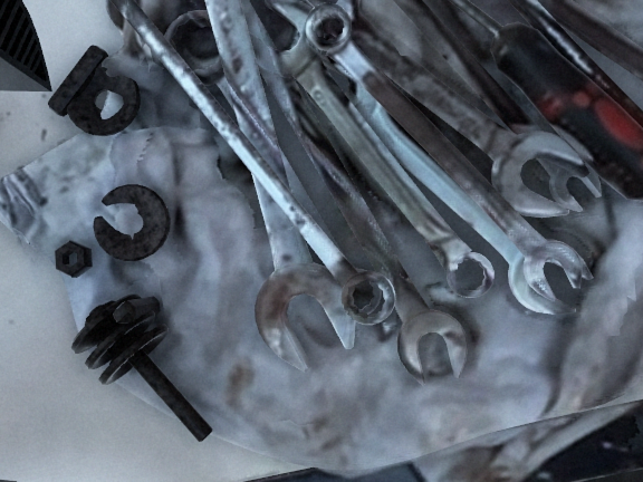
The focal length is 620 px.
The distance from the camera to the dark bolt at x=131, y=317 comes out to 22cm.
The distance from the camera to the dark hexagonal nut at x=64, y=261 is 25cm.
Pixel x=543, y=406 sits 25cm from the camera.
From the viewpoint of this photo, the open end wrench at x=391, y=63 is 26cm away.
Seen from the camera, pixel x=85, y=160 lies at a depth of 26cm.
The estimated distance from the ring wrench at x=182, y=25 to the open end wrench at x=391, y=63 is 9cm.
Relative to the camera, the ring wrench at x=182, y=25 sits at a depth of 26cm.
